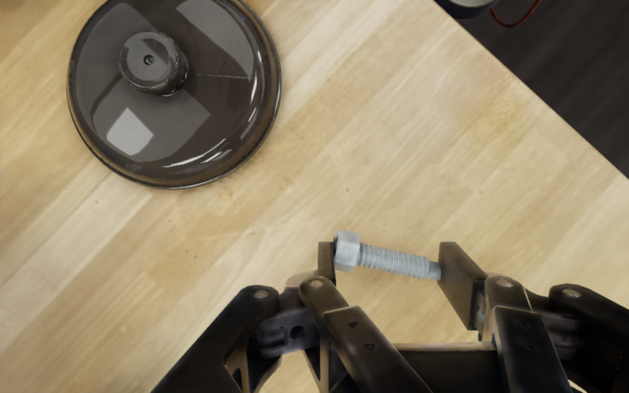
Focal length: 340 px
Operator: Estimate how far from the lens the point at [452, 21] is. Report lengths in centimetres. Digits only.
Robot: 20
Operator: Can you tell if the point at [530, 113] is more than 40 cm away from the camera? Answer yes or no.
Robot: No.
Operator: Let me know the depth of the grey bolt seen at [351, 255]. Report lengths in centimetres. Digits only.
Robot: 15
